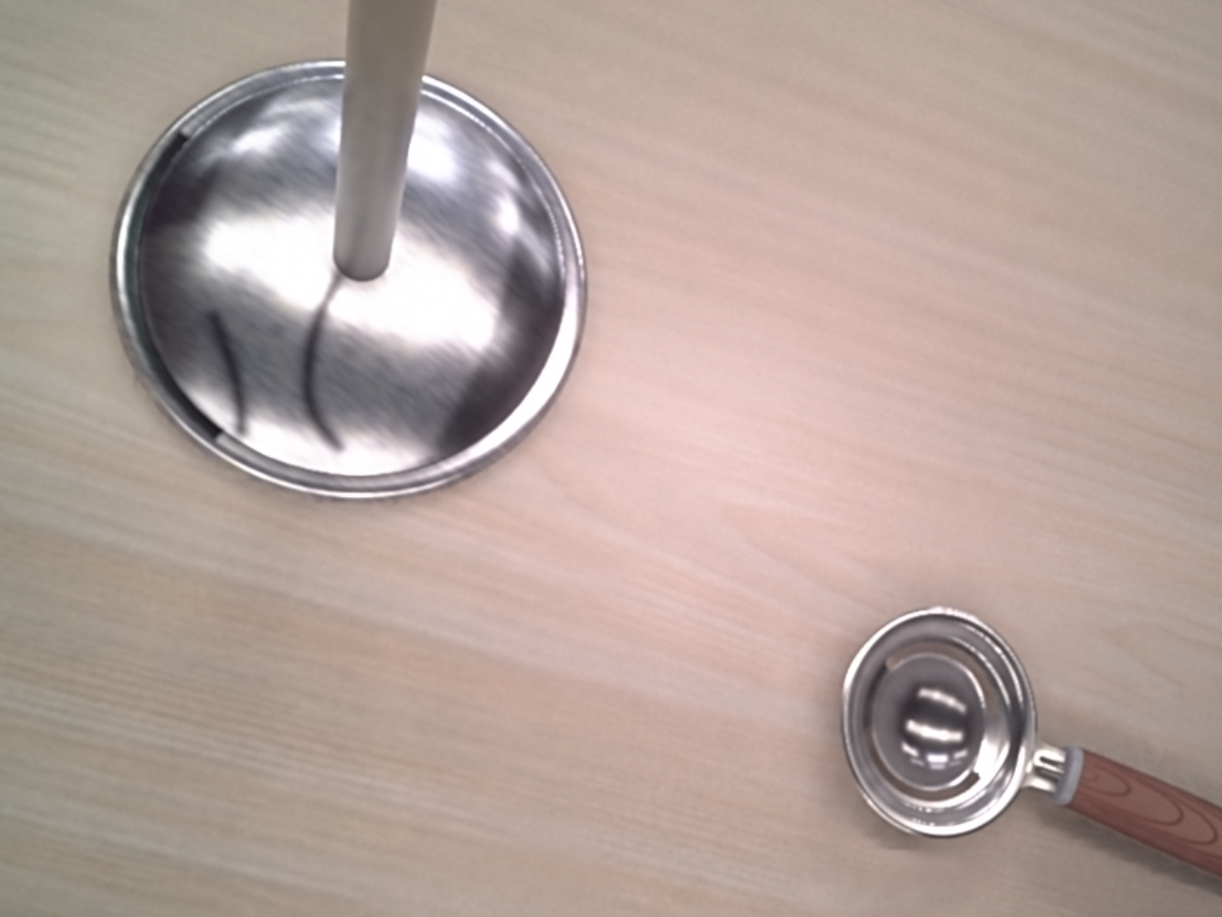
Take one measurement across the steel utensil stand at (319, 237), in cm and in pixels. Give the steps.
Real size: about 14.9 cm
Edge pixels: (219, 87), (476, 474)
Apparent size = sqrt((476 - 219)^2 + (474 - 87)^2) = 465 px
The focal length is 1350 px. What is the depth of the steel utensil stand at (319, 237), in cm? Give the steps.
Depth = focal length * real size / apparent size = 1350 * 14.9 / 465 = 43.3 cm
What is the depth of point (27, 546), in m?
0.39
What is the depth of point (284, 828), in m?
0.40
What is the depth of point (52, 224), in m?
0.41
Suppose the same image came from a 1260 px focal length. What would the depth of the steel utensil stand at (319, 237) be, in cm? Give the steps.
Depth = focal length * real size / apparent size = 1260 * 14.9 / 465 = 40.4 cm
